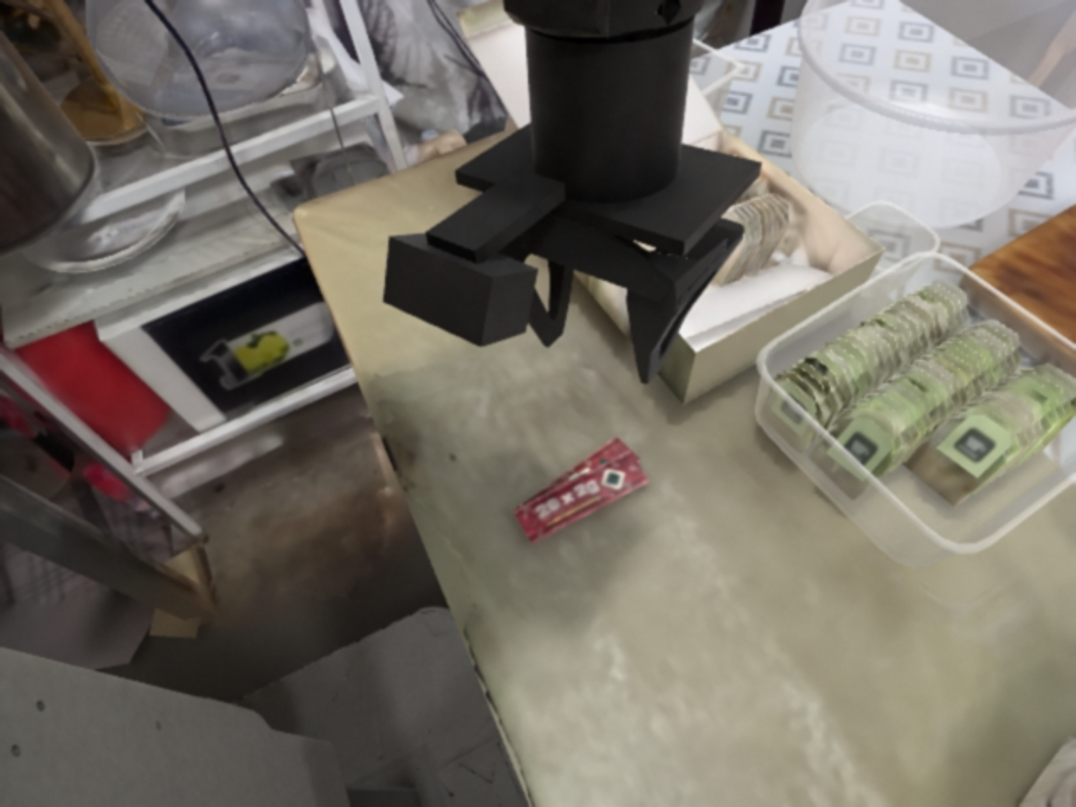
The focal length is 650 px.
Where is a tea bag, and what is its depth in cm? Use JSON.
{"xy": [974, 456], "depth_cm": 37.5}
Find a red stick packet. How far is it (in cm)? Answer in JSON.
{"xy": [627, 479], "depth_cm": 42.2}
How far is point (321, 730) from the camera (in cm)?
81.1
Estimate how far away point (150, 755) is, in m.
0.290
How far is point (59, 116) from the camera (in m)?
0.729
